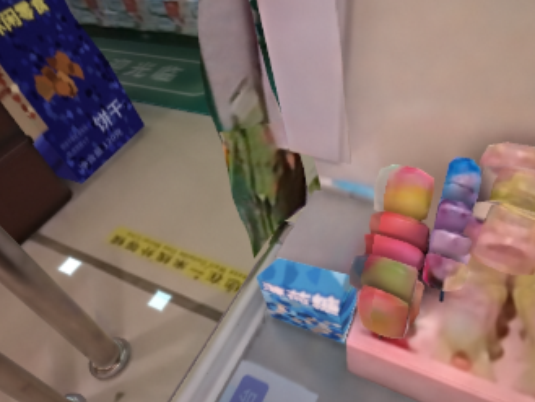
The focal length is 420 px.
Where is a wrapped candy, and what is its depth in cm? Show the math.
Position in the image: (456, 222)
Opposite edges: (437, 213), (469, 219)
Apparent span = √((469 - 437)² + (219 - 213)²) = 33 px
Physical span ≈ 2.3 cm
Distance from the camera = focal length × physical span / apparent span = 420 × 2.3 / 33 = 29.3 cm
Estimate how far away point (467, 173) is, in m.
0.319
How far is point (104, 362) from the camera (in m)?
1.226
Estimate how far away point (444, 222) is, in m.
0.315
